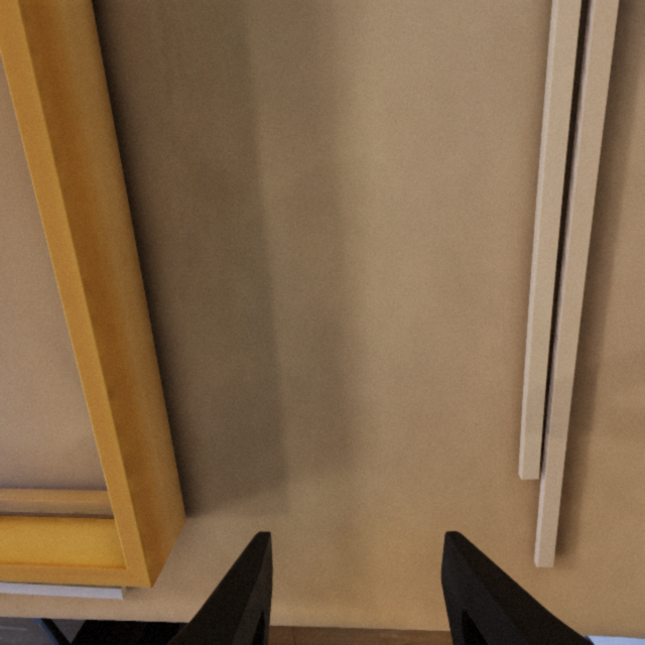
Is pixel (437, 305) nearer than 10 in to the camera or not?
yep
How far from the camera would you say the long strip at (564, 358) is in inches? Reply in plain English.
The estimated depth of the long strip at (564, 358) from the camera is 5.4 in.
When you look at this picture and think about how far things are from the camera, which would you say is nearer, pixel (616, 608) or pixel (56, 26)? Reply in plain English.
Between pixel (616, 608) and pixel (56, 26), the one that comes first in depth is pixel (56, 26).
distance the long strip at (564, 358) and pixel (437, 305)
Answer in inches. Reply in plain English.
Measured point to point, the long strip at (564, 358) and pixel (437, 305) are 1.6 in apart.
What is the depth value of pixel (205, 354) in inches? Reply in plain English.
From where the picture was taken, pixel (205, 354) is about 6.0 in away.
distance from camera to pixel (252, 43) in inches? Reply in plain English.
The distance from the camera to pixel (252, 43) comes out to 4.8 in.
